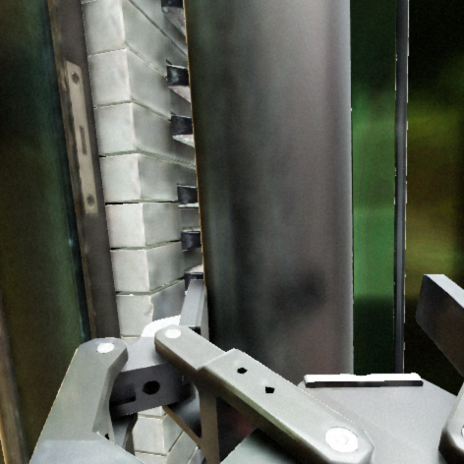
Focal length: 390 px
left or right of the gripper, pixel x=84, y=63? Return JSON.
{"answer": "left"}

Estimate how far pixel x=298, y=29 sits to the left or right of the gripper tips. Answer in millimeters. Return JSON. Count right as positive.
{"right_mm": -10}

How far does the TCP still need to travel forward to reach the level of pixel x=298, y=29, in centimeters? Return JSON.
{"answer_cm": 0.6}

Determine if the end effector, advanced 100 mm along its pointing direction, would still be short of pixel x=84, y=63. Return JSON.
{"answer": false}

